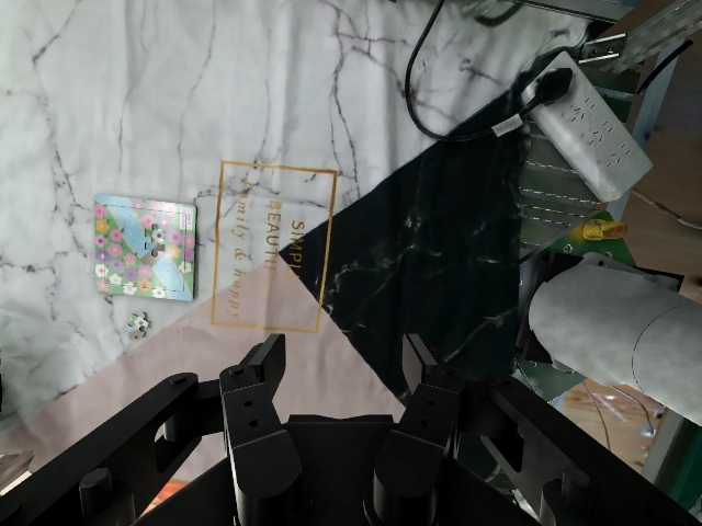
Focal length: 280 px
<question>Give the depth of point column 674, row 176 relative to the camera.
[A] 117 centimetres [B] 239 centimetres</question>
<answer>A</answer>
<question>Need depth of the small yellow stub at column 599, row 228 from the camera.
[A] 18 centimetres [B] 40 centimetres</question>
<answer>B</answer>
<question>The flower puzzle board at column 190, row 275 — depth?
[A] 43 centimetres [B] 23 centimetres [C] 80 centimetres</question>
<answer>A</answer>
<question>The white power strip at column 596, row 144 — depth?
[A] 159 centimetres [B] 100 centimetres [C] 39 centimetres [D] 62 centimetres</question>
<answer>C</answer>
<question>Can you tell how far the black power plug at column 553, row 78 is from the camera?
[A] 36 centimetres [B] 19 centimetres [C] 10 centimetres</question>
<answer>A</answer>
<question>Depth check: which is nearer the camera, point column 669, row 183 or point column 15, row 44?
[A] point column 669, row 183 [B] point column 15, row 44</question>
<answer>B</answer>
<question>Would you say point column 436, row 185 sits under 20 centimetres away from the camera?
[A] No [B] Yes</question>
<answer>A</answer>
